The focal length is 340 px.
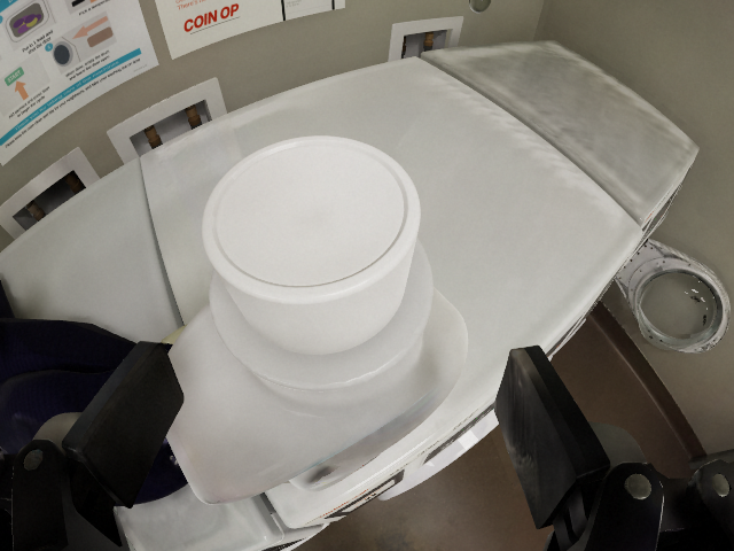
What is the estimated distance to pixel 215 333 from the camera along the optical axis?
0.368ft

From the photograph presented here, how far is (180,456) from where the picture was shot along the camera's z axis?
111mm

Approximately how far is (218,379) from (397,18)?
0.991m

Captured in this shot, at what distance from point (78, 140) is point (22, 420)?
614mm

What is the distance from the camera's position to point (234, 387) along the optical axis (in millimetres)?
104

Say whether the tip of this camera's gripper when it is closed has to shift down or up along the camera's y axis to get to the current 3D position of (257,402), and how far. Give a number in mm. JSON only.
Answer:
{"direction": "down", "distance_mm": 21}

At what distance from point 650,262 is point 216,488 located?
1504 millimetres

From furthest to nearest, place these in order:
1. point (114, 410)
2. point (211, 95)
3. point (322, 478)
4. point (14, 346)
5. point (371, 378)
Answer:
point (211, 95)
point (14, 346)
point (322, 478)
point (371, 378)
point (114, 410)

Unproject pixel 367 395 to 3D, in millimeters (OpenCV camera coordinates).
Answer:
(0, 33, 90)

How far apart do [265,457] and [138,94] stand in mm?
754

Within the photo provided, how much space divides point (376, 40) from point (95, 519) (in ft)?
3.329

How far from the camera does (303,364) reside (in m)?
0.077

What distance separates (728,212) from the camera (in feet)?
2.330

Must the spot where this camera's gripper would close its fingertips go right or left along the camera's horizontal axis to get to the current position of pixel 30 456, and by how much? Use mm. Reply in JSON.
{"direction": "left", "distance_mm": 51}

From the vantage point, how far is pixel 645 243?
3.318 ft

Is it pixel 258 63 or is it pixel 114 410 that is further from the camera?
pixel 258 63

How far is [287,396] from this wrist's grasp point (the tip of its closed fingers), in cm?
2.2

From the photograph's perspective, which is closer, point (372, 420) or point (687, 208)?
point (372, 420)

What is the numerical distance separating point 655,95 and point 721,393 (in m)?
1.373

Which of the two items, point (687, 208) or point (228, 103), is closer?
point (228, 103)

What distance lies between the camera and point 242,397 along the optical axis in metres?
0.102

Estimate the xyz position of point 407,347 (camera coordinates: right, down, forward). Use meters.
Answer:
(0.010, 0.017, 0.080)

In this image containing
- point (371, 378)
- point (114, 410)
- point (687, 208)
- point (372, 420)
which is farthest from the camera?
point (687, 208)

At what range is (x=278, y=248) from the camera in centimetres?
6.3

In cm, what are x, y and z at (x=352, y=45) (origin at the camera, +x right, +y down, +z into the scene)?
(-3.8, -60.5, 75.2)

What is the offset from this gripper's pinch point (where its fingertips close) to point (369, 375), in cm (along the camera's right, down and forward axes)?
(0.9, 0.3, -1.3)

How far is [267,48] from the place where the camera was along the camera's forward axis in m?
0.634
